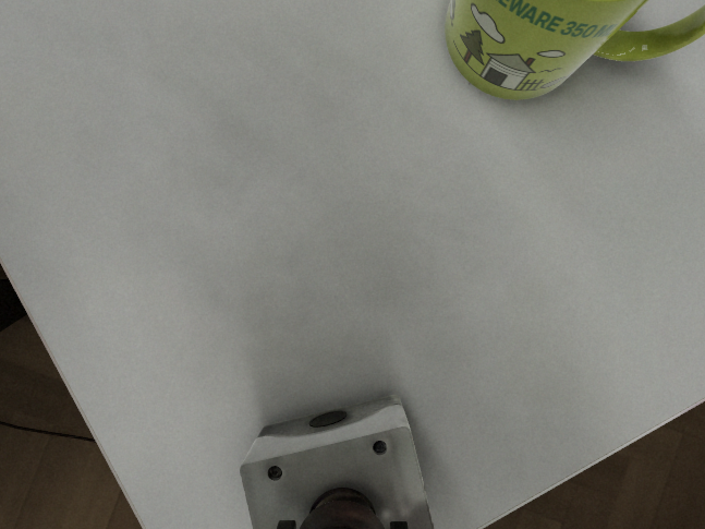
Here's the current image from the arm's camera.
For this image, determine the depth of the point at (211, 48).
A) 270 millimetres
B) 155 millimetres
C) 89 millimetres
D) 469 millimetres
A
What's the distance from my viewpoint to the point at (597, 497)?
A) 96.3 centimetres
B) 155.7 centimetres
A
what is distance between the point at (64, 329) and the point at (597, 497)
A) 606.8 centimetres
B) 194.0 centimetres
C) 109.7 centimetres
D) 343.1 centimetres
C
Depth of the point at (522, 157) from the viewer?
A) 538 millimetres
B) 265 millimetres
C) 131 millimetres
B
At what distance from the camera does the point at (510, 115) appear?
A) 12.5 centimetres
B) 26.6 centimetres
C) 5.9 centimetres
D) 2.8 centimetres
B
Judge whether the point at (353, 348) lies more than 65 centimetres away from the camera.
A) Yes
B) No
B
